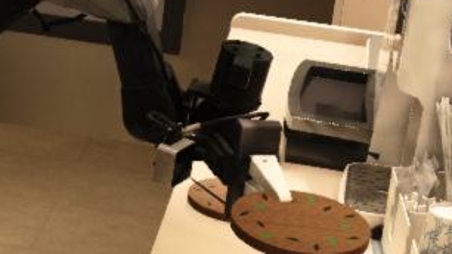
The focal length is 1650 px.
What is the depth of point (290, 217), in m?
1.589
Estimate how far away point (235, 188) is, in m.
1.691
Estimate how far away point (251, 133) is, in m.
1.670
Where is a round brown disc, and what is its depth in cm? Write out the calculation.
Position in the image: (272, 225)
Edge pixels: (230, 215), (370, 238)
Size in pixels = sqrt((370 - 230)^2 + (238 - 215)^2) = 142 px
True size: about 13.5 cm
Distance = focal length * true size / size in pixels = 1650 * 13.5 / 142 = 156.9 cm
